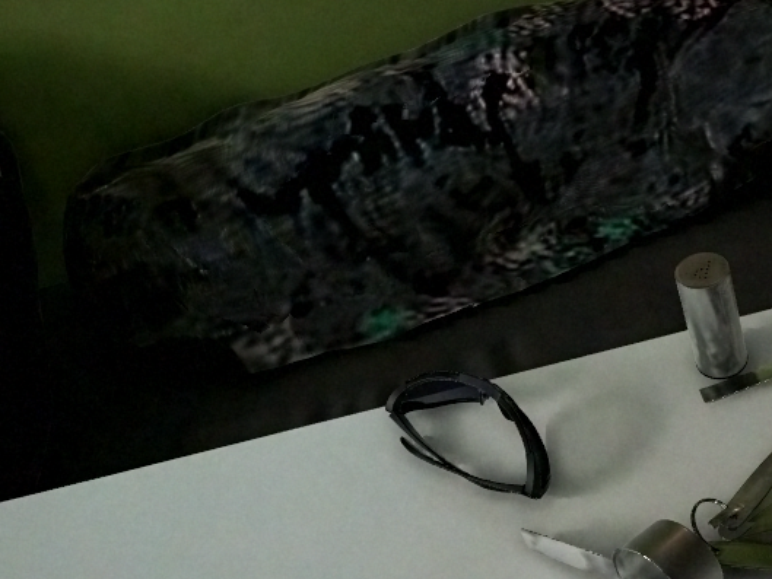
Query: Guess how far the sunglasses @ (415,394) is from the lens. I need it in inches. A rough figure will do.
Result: roughly 29 inches
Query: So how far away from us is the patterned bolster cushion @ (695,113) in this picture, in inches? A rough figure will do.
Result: roughly 41 inches
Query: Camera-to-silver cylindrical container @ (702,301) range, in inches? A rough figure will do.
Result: roughly 25 inches
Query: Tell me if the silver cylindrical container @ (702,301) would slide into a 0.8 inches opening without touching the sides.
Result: no
